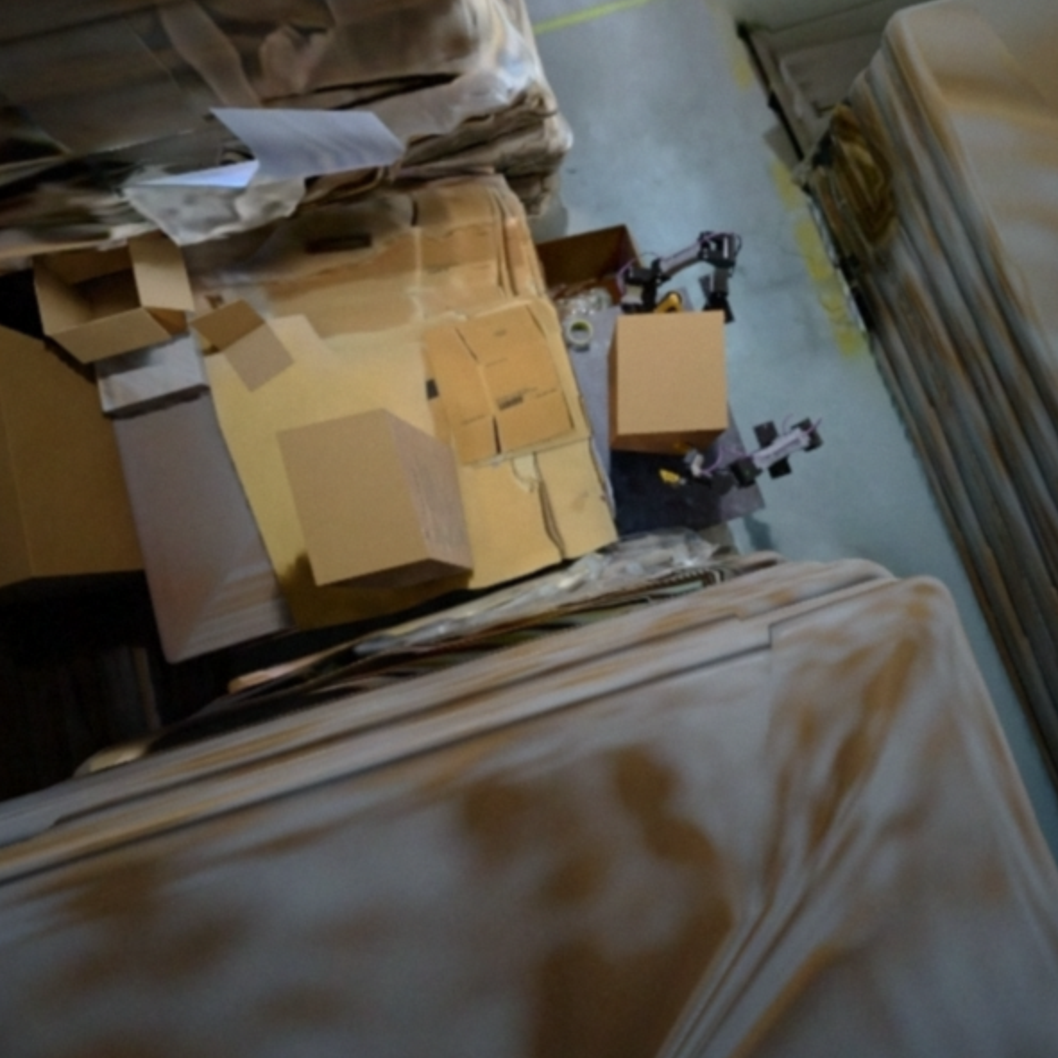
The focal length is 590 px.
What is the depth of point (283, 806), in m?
0.725
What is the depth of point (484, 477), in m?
1.951
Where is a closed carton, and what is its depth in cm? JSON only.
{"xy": [378, 500], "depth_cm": 140.6}
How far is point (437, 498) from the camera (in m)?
1.619
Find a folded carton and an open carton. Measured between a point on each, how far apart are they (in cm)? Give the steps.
Folded carton: at (507, 389), depth: about 200.0 cm
Open carton: at (113, 321), depth: about 175.6 cm
Offset across the image: about 115.1 cm
Depth offset = 200.0 - 175.6 = 24.4 cm
Straight-line distance = sqrt(offset across the image^2 + depth offset^2) = sqrt(115.1^2 + 24.4^2) = 117.7 cm
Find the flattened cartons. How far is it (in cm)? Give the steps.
Pixel: (410, 269)
Edge pixels: (343, 206), (454, 590)
Size in the image = sqrt((454 - 343)^2 + (590 - 206)^2) = 400 px
Physical size: about 139.9 cm
Depth = focal length * physical size / size in the image = 590 * 139.9 / 400 = 206.4 cm
